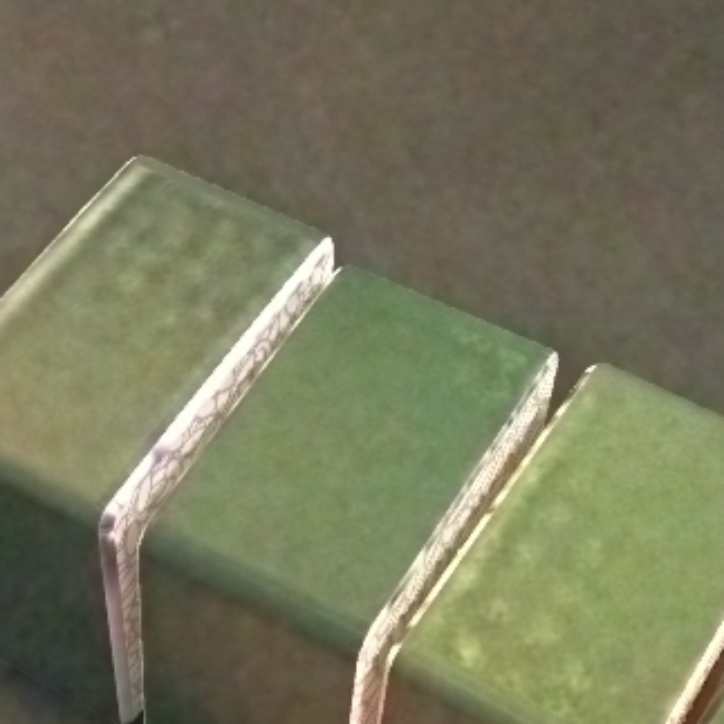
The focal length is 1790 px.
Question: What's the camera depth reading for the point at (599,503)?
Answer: Seen from the camera, the point at (599,503) lies at a depth of 145 millimeters.

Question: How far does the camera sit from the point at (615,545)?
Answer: Seen from the camera, the point at (615,545) lies at a depth of 142 millimeters.

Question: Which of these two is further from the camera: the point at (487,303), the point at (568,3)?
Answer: Checking the point at (487,303) against the point at (568,3), the farther from the camera turns out to be the point at (568,3).

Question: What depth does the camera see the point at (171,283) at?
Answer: The distance from the camera to the point at (171,283) is 157 millimeters.

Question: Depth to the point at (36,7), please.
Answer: The point at (36,7) is at a depth of 242 millimeters.

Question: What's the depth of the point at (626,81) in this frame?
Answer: The camera sees the point at (626,81) at a depth of 240 millimeters.

